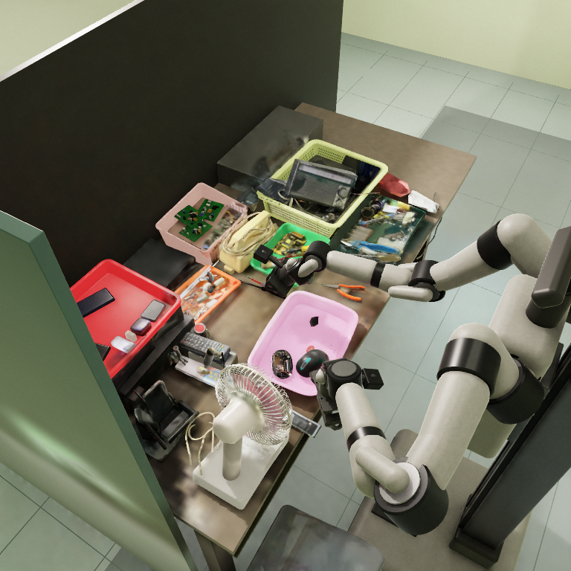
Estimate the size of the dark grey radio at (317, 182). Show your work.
True size ≈ 20.7 cm
Opposite edges: (289, 175), (350, 192)
Apparent size = √((350 - 289)² + (192 - 175)²) = 63 px
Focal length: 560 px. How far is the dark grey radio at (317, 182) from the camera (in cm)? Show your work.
Distance = focal length · true size / apparent size = 560 · 20.7 / 63 = 184.0 cm
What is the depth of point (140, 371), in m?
1.41
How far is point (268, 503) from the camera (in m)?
1.29
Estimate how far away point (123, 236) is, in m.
1.66
